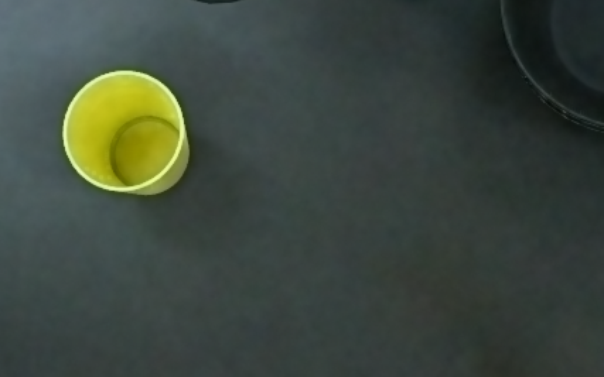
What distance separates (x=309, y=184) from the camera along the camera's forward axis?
3.718 ft

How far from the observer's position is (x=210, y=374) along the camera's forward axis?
111.9 centimetres

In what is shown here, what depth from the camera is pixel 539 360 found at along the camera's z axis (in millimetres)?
1097

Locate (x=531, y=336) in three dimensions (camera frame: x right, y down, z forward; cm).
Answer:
(15.1, 9.7, 110.0)

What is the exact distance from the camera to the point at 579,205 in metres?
1.111

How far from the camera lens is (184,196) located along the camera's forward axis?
1141mm

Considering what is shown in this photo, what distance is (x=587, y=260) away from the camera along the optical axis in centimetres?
110.5

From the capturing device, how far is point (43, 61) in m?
1.168

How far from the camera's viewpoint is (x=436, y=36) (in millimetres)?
1141

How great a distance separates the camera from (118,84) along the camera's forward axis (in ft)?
3.564

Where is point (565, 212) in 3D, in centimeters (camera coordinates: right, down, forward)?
(17.4, 1.6, 111.1)

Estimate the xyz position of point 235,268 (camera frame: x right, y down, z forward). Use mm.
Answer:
(-45, 54, 1129)
